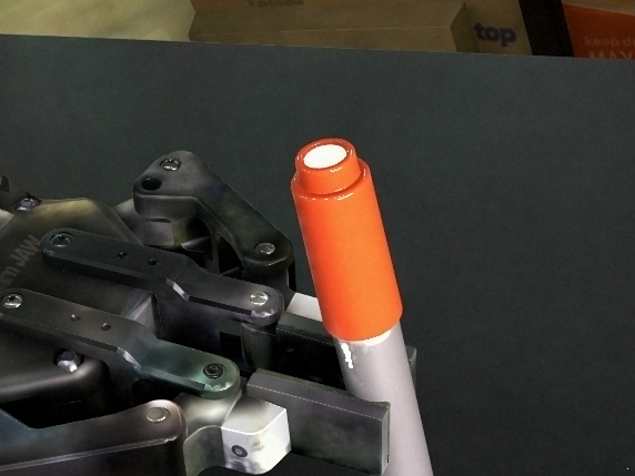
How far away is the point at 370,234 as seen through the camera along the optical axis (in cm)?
34.5

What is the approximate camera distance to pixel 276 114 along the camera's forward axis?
2.769ft

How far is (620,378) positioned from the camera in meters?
0.618

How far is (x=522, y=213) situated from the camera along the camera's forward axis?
0.716 meters

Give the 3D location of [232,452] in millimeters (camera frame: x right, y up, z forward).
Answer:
(-21, -53, 378)

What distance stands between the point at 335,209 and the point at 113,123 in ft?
1.866

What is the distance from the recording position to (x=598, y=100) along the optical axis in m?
0.763

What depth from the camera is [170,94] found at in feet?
2.936

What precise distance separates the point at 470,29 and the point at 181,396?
1.672 meters

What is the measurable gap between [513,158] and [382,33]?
127.7 centimetres

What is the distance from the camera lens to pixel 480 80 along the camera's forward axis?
808mm

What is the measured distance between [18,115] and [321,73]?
0.642 feet

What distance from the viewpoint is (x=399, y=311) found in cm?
36.2

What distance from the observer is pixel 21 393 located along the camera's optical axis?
385mm

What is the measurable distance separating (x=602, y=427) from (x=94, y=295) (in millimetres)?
267

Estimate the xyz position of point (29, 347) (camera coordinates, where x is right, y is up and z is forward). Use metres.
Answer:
(-0.073, -0.028, 0.392)

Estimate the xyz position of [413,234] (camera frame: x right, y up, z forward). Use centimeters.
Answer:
(4.6, 0.2, 72.9)

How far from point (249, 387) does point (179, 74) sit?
1.804ft
